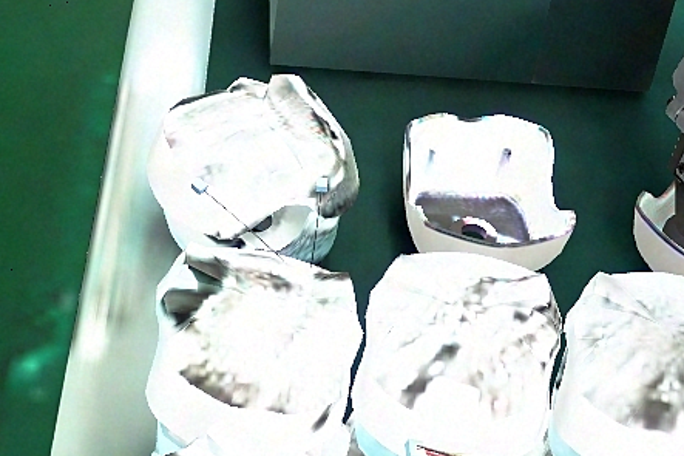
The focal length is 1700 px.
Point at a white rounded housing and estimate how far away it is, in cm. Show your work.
Position in the image: (482, 396)
Opposite edges: (366, 345), (551, 371)
Size in the image = √((551 - 366)² + (371 - 345)²) = 187 px
Real size ≈ 6.2 cm
Depth = focal length · real size / size in the image = 1700 · 6.2 / 187 = 56.4 cm
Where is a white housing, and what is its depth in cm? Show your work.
Position in the image: (499, 155)
Opposite edges: (403, 190), (552, 194)
Size in the image = √((552 - 403)² + (194 - 190)²) = 149 px
Real size ≈ 6.7 cm
Depth = focal length · real size / size in the image = 1700 · 6.7 / 149 = 76.4 cm
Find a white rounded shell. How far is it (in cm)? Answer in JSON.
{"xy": [655, 359], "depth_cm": 56.4}
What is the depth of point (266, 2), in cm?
90.5
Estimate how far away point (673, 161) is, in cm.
69.8
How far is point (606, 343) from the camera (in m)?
0.569
